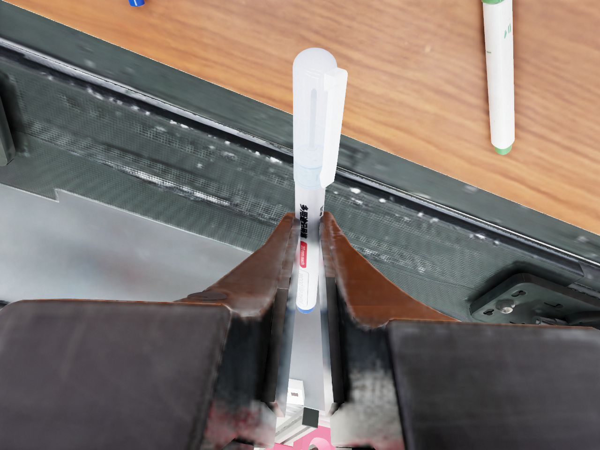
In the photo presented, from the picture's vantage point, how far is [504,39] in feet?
0.60

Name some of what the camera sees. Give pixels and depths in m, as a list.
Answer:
- translucent pen cap [314,86]: 0.092 m

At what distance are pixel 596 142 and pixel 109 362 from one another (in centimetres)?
29.4

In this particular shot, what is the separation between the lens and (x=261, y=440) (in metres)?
0.07

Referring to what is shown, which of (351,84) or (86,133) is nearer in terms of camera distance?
(351,84)

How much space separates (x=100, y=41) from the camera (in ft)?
0.78

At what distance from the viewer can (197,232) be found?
0.33 m

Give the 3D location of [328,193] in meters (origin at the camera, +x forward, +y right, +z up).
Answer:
(0.284, 0.022, 0.025)

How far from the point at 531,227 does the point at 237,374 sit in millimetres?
339

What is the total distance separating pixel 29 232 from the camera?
0.37 m

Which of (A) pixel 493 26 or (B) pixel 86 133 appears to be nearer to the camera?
(A) pixel 493 26

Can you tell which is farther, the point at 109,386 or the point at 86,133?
the point at 86,133

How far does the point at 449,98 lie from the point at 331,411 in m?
0.20

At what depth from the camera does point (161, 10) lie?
0.20 m

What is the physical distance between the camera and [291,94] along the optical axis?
23.2 cm

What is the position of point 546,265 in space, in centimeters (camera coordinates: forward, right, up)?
(31.3, 21.3, -3.5)

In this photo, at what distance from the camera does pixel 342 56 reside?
8.30 inches

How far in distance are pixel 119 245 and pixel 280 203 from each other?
7.19 inches
